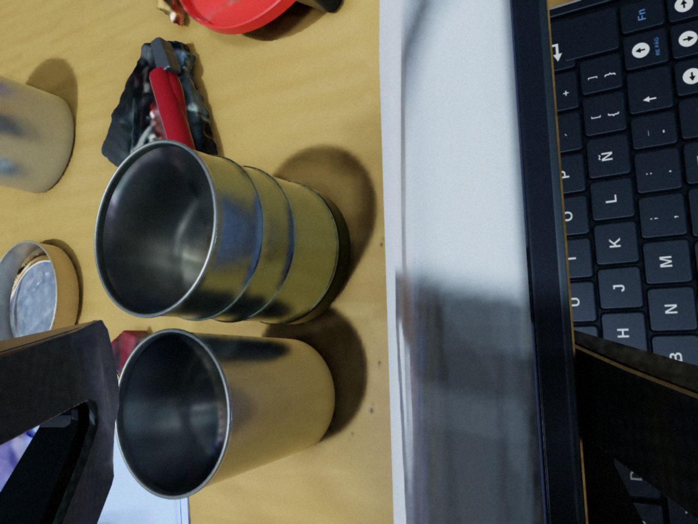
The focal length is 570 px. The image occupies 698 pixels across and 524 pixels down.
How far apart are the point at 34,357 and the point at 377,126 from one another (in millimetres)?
265

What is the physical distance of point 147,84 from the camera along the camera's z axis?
387mm

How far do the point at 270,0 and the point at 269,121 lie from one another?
0.067m

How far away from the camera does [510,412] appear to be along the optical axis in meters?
0.057

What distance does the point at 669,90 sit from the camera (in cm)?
21.7

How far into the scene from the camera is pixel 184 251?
30.8cm

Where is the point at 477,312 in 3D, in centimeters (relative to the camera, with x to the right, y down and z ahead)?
(1.4, 0.5, 6.1)

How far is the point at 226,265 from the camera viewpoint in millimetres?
235

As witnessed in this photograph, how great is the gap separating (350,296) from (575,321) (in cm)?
12.0

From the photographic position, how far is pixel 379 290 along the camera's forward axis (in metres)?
0.298

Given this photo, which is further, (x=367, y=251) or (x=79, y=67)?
(x=79, y=67)

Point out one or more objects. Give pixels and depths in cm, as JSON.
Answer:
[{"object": "open tin can", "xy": [173, 194], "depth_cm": 29.0}]

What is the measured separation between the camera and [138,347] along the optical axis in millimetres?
260

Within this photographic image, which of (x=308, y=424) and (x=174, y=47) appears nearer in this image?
(x=308, y=424)

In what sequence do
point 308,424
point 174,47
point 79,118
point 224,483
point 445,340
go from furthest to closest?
1. point 79,118
2. point 174,47
3. point 224,483
4. point 308,424
5. point 445,340

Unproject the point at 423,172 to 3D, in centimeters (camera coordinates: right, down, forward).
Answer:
(0.9, -1.1, 6.9)

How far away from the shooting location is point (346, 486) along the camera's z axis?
0.295 m

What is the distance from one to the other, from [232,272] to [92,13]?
1.109 feet
